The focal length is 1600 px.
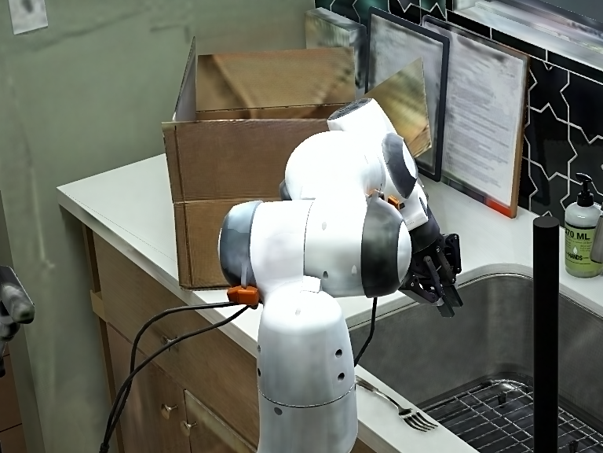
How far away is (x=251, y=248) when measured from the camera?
69.90 inches

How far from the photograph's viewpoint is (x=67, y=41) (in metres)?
3.123

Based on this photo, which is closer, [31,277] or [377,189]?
[377,189]

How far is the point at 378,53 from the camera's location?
3.197 meters

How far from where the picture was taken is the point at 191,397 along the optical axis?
2995mm

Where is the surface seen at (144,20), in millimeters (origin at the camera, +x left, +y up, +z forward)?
(315, 412, 3200)

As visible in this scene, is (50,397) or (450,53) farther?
(50,397)

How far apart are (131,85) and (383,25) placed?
0.523 metres

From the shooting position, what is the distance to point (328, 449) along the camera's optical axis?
177.6 centimetres

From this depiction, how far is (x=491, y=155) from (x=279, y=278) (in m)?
1.265

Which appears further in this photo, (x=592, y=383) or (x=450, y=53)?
(x=450, y=53)

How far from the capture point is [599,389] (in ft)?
8.836

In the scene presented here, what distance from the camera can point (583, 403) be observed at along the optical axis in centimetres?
273.8

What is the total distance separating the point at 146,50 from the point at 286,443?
5.242ft

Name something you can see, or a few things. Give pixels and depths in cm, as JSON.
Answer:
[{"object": "steel fork", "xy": [358, 381], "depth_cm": 247.8}, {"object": "sink bottom grid", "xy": [489, 384], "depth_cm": 285.9}]

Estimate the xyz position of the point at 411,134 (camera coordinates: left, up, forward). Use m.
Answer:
(-0.189, 0.158, 2.741)

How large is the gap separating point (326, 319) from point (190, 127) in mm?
960

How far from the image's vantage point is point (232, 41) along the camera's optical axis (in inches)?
131.19
